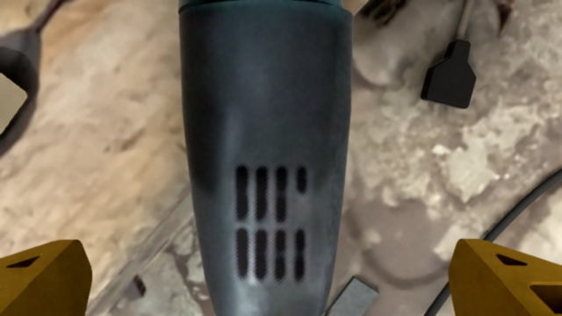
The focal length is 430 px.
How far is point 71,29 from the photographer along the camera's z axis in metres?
0.188

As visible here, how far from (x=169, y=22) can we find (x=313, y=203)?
10.4 cm

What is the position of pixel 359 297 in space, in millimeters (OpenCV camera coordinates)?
(63, 111, 344)

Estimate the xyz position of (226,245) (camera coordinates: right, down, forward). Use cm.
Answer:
(-1.8, 2.9, 14.4)

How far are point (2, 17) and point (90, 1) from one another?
38 mm

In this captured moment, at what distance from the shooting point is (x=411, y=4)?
1.072 ft

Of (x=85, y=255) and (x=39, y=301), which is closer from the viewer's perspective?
(x=39, y=301)

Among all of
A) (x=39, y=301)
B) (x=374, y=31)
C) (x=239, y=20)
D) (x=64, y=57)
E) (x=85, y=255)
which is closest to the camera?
(x=39, y=301)

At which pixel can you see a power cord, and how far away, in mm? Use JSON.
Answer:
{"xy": [503, 226], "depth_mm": 337}

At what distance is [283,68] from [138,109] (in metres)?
0.083

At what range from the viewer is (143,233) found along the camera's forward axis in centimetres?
19.1

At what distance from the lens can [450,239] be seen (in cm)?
34.4

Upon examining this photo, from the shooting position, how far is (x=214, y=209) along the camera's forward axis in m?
0.143

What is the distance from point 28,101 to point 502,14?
1.059 ft

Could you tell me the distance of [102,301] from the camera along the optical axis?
348mm

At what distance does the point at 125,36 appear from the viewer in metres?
0.187

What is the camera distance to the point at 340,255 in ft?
1.130

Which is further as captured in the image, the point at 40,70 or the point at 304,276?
the point at 40,70
